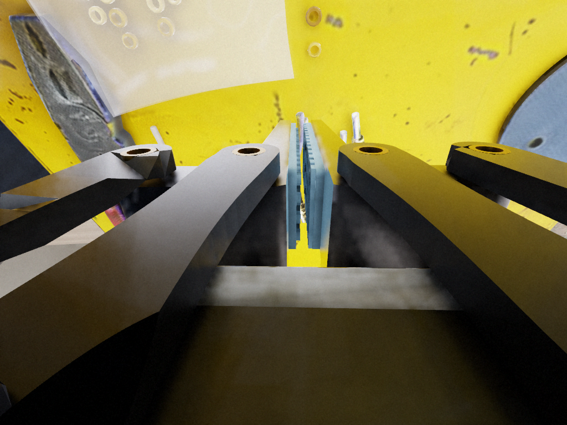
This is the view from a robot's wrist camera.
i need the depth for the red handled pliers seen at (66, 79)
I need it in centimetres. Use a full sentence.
The estimated depth of the red handled pliers seen at (66, 79) from the camera is 11.9 centimetres.
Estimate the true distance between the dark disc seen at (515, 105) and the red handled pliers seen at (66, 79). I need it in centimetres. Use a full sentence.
Measured point to point, the dark disc seen at (515, 105) and the red handled pliers seen at (66, 79) are 21.7 centimetres apart.
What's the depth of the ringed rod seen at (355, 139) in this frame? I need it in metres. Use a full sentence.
In this image, the depth of the ringed rod seen at (355, 139) is roughly 0.141 metres.
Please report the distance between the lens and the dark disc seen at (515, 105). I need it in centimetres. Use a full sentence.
In camera coordinates, the dark disc seen at (515, 105) has a depth of 13.0 centimetres.
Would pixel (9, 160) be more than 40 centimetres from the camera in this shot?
no
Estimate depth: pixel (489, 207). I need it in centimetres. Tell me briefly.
Pixel (489, 207) sits 2.6 centimetres from the camera.
